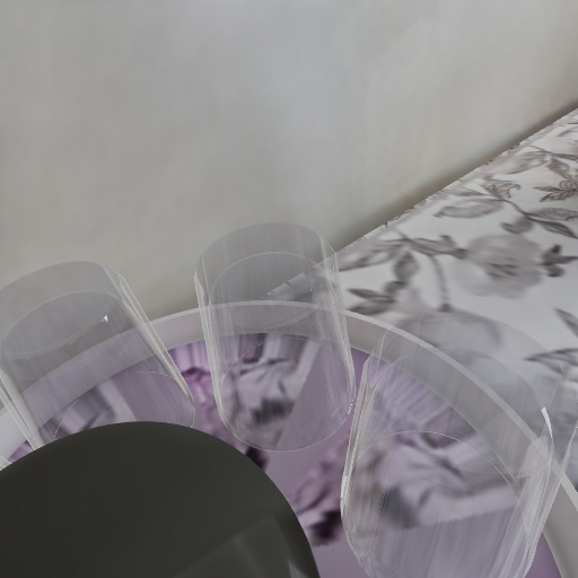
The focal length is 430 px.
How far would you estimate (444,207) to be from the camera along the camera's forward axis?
14.80 inches

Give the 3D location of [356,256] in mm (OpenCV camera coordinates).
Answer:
(52, -25, 334)

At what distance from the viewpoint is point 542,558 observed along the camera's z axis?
6.67 inches

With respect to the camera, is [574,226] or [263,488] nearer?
[263,488]

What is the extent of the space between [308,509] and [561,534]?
0.101m

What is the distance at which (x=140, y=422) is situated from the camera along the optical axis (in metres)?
0.114

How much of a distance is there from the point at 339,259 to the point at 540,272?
0.459ft

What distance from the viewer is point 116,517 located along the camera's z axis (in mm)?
93

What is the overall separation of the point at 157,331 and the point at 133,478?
0.178 meters

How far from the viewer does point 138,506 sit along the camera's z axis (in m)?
0.095

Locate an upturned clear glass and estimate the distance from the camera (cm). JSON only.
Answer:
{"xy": [492, 466], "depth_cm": 10.8}

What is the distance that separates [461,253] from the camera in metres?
0.325

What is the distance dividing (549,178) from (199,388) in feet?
1.183

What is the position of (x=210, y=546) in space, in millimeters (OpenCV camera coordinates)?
(-16, 53, 90)

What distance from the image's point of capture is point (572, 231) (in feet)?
1.088

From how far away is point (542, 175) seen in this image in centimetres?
40.1

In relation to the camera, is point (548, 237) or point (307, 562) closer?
point (307, 562)

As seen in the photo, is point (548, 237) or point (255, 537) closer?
point (255, 537)
